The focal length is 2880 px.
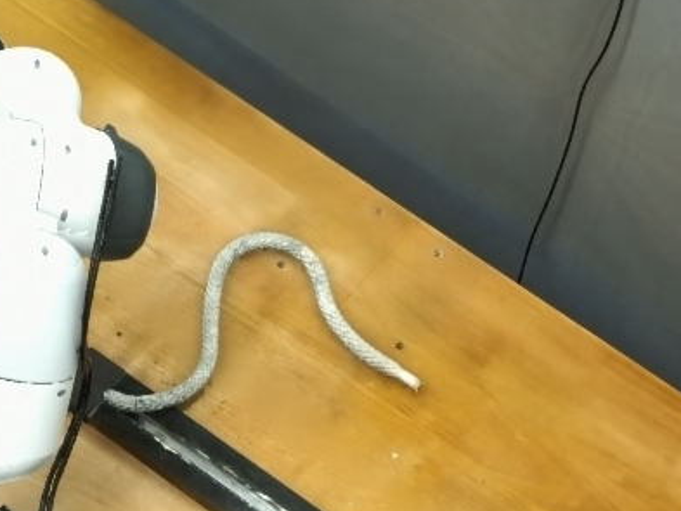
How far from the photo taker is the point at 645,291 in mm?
3262

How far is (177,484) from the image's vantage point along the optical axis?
115.84 inches

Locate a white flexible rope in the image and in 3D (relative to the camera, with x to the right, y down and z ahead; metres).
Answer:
(319, 288), at (-0.022, 0.035, 3.100)

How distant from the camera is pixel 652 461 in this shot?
3049 mm

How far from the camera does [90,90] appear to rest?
127.19 inches

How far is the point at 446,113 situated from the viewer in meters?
3.31

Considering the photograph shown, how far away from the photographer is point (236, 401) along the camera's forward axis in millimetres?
3023

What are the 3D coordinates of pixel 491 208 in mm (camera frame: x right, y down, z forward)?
(176, -55, 3365)

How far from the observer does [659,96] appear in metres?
3.04

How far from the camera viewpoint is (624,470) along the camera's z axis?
3.04 meters

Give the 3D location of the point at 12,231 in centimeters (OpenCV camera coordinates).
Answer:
(-26.6, -2.0, 234.5)

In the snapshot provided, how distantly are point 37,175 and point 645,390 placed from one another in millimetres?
956

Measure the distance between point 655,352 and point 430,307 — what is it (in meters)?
0.33

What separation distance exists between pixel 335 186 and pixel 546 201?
0.24m
